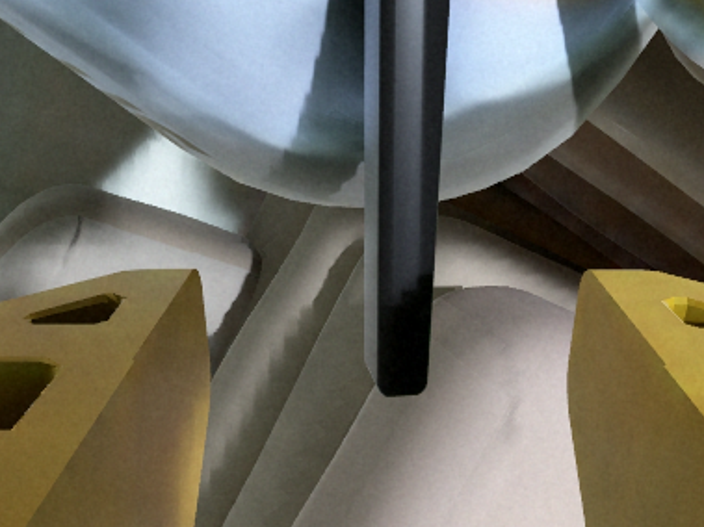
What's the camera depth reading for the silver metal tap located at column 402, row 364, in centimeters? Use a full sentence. Seen from the camera, the silver metal tap located at column 402, row 364 lies at a depth of 11.3 cm.
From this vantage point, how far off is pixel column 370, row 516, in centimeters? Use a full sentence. Along the camera's viewing axis, pixel column 370, row 516 is 36.9 cm out.
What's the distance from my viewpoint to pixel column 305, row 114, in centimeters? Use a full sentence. From the viewpoint of this photo, pixel column 305, row 114 is 13.1 cm away.
